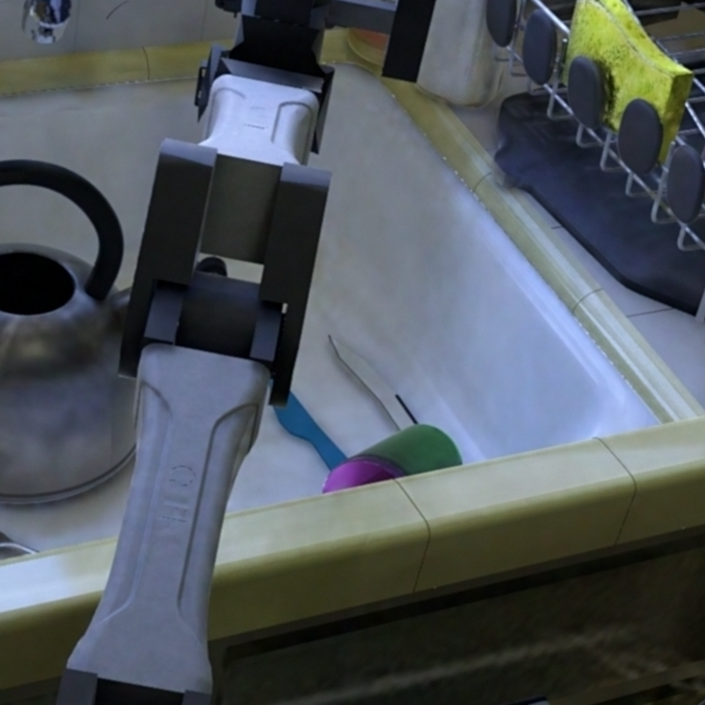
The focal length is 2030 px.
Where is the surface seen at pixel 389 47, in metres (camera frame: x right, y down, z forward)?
(0.025, -0.208, 1.381)

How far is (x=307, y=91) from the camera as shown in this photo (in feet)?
4.04

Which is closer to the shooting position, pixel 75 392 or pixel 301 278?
pixel 301 278

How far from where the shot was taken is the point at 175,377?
39.74 inches

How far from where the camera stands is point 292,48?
1279 millimetres

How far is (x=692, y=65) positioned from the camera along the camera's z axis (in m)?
1.74

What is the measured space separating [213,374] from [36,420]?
1.399 feet

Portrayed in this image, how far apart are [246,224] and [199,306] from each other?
0.209ft

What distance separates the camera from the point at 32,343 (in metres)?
1.41

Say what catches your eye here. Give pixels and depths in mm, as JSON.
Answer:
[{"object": "faucet swivel spout", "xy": [49, 5], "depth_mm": 1258}, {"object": "metal kettle", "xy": [17, 433], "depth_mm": 1413}]

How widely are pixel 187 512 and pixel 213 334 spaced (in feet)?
0.37

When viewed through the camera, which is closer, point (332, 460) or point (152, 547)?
point (152, 547)

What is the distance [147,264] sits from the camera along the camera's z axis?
103.6 centimetres

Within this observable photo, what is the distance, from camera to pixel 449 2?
159.0cm

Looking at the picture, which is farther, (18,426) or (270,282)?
(18,426)

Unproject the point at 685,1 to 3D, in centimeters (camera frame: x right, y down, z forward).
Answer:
(28.6, -30.2, 173.9)

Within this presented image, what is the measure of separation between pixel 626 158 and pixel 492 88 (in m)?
0.22

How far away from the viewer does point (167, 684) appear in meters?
0.90
